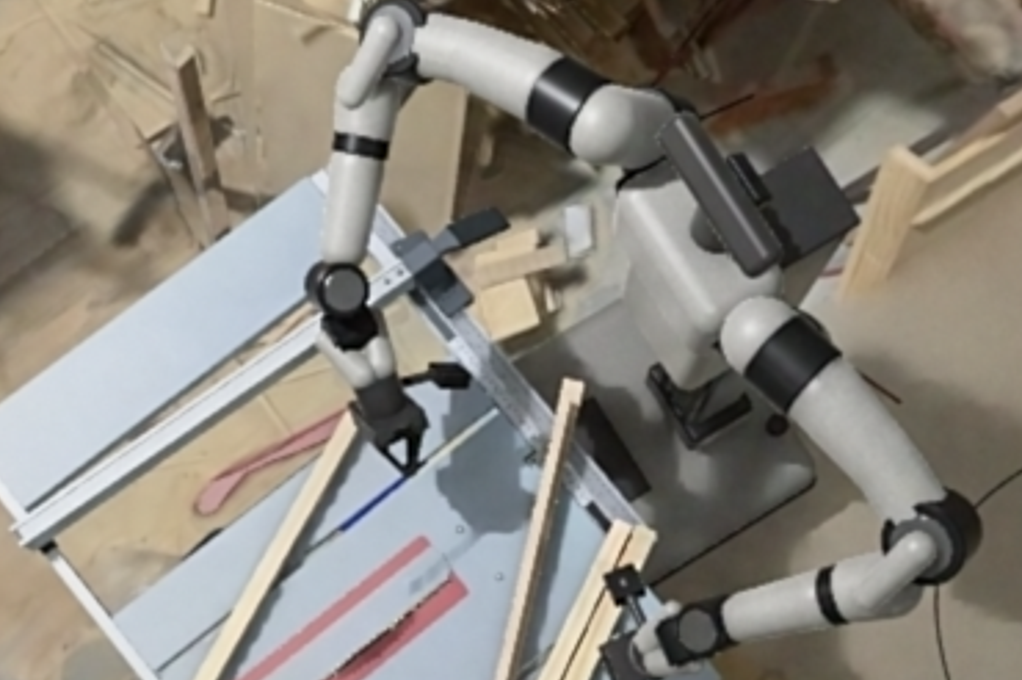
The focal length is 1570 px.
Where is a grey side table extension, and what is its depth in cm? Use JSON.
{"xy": [211, 327], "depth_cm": 209.4}
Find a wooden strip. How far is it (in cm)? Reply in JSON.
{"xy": [606, 623], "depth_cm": 204.3}
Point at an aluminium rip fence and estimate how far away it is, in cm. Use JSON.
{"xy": [84, 493], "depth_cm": 200.2}
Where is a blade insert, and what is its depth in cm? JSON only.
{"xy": [415, 568], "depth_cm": 206.0}
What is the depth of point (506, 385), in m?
2.123
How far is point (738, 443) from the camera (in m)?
2.827
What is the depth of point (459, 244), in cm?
208.5
